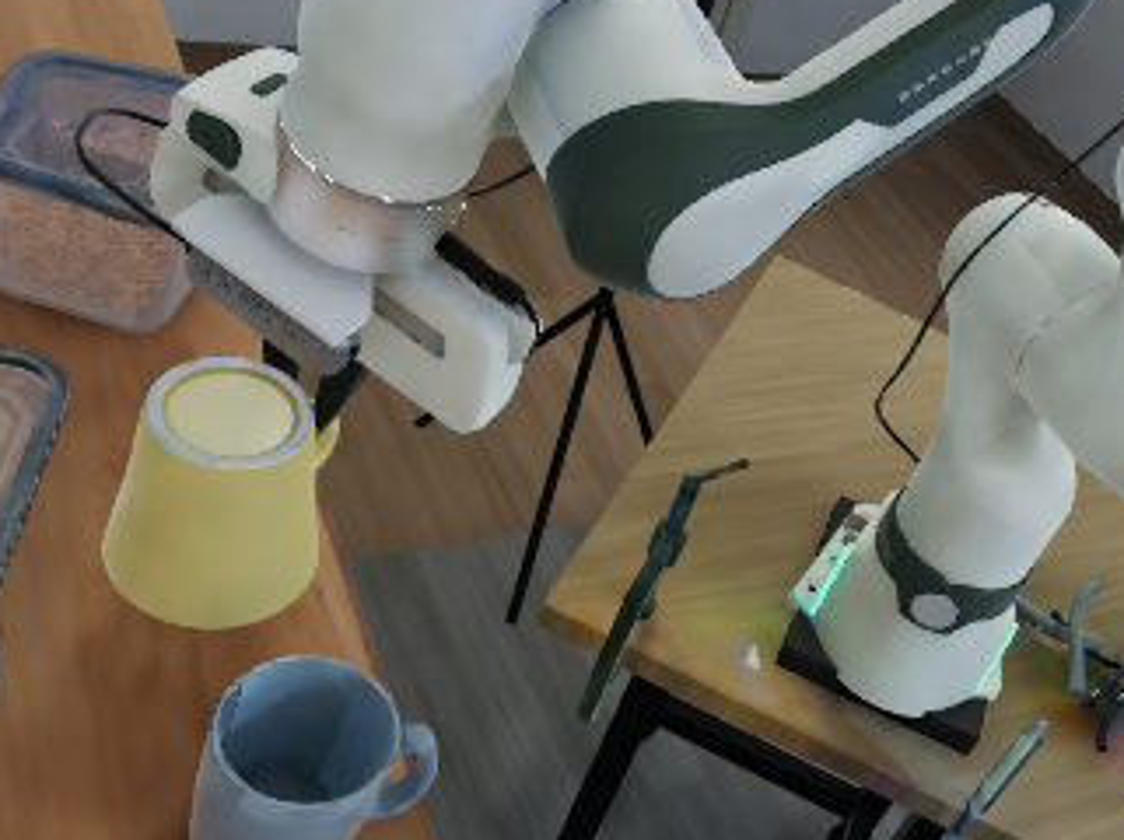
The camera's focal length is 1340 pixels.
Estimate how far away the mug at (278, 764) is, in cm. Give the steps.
Real span ≈ 9.1 cm
Edge pixels: (217, 703), (353, 839)
Apparent span = √((353 − 217)² + (839 − 703)²) = 192 px
Depth = focal length × real span / apparent span = 1340 × 9.1 / 192 = 63.5 cm
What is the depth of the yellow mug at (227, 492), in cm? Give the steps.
Real span ≈ 13.9 cm
Edge pixels: (188, 626), (265, 364)
Apparent span = √((265 − 188)² + (626 − 364)²) = 273 px
Depth = focal length × real span / apparent span = 1340 × 13.9 / 273 = 68.2 cm
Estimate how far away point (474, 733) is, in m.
1.848
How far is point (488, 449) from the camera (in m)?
2.275
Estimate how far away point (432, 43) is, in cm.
50.7
